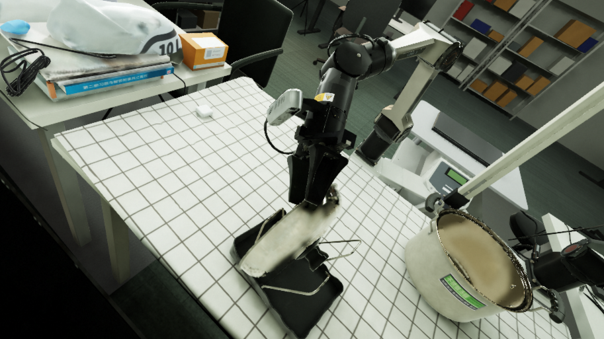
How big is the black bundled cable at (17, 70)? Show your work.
Real span ≈ 9.0 cm
Endpoints: (6, 83), (40, 48)
Span in the image = √((40 - 6)² + (83 - 48)²) = 49 px
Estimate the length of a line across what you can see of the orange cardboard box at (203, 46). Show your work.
Real span ≈ 12.1 cm
Endpoints: (202, 33), (207, 68)
Span in the image = √((207 - 202)² + (68 - 33)²) = 35 px
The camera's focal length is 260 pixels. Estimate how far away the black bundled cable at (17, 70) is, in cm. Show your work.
Distance = focal length × real span / span in the image = 260 × 9.0 / 49 = 47.8 cm
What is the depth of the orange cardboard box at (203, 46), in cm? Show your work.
Distance = focal length × real span / span in the image = 260 × 12.1 / 35 = 89.9 cm
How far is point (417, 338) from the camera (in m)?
0.515
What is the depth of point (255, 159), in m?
0.686
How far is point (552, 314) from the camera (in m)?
0.487
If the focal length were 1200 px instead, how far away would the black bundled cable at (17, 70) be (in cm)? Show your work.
Distance = focal length × real span / span in the image = 1200 × 9.0 / 49 = 220.4 cm
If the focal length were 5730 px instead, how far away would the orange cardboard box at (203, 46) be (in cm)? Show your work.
Distance = focal length × real span / span in the image = 5730 × 12.1 / 35 = 1980.9 cm
